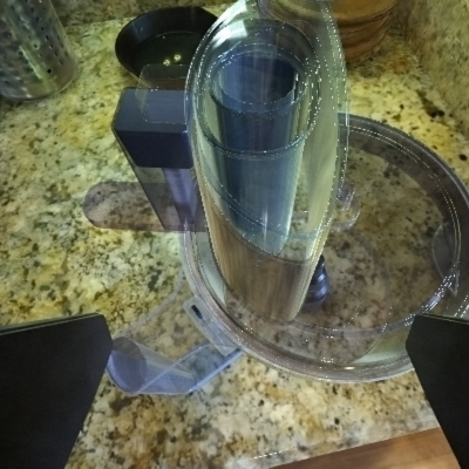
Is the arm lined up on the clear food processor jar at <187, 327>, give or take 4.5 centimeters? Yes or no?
no
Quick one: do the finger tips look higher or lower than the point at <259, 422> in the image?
higher
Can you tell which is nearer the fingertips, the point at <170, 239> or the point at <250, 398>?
the point at <250, 398>
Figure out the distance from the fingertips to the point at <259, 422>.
27.1 centimeters
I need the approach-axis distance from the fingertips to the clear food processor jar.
8.7 centimeters
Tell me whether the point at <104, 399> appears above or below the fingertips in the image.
below
